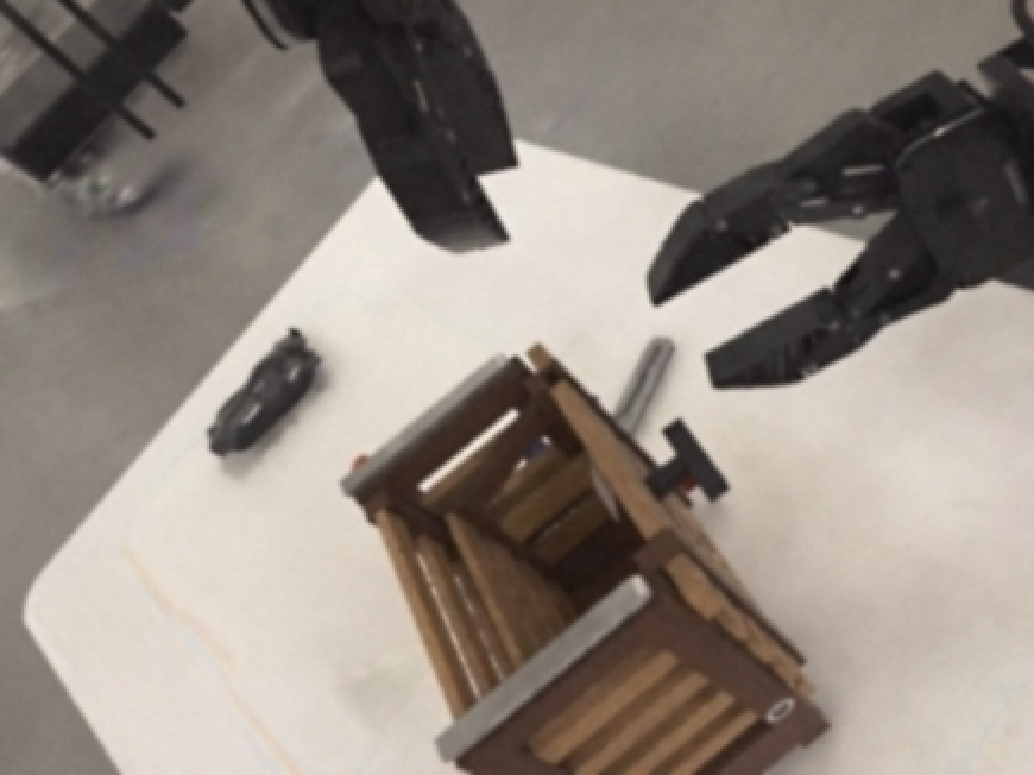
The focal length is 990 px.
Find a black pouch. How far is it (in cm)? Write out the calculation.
Position in the image: (262, 405)
Opposite edges: (216, 453), (306, 349)
Size in pixels = sqrt((306 - 216)^2 + (453 - 349)^2) = 138 px
Real size: about 11.6 cm
Depth = focal length * real size / size in pixels = 990 * 11.6 / 138 = 83.2 cm
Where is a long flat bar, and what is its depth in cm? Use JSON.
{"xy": [664, 348], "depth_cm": 72.9}
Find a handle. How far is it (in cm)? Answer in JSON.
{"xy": [676, 469], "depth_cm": 46.8}
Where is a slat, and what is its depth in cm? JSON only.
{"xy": [609, 464], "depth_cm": 43.5}
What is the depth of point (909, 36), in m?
1.922
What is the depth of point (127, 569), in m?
0.854
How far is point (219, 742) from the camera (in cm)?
70.7
